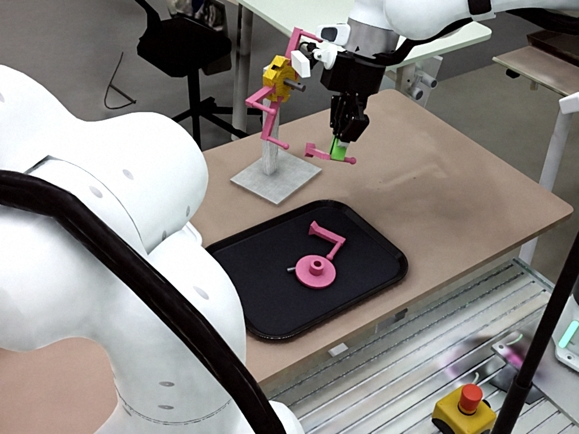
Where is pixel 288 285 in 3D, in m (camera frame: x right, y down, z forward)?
(-0.002, 0.123, 1.221)

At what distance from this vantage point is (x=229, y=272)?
124.0 cm

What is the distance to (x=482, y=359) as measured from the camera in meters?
1.278

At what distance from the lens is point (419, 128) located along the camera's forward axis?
1.645 metres

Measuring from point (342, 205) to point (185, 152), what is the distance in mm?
880

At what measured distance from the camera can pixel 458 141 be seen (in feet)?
5.275

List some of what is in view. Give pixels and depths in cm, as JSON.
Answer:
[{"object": "pink angular bar", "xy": [310, 150], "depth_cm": 121.5}, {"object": "pink disc", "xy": [305, 270], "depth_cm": 123.2}, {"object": "stand", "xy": [269, 170], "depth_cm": 145.5}]

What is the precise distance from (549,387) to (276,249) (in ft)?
1.826

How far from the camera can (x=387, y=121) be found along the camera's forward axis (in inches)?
65.56

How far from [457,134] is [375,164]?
0.253 meters

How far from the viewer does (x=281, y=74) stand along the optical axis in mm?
1289

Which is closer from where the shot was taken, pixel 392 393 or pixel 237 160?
pixel 392 393

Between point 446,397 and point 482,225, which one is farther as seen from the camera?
point 482,225

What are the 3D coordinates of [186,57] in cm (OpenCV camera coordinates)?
(-42.4, -65.8, 278.8)

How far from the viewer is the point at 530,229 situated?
1372 millimetres

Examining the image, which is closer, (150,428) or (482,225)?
(150,428)

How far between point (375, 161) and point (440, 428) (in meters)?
0.620

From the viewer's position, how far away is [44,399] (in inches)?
40.37
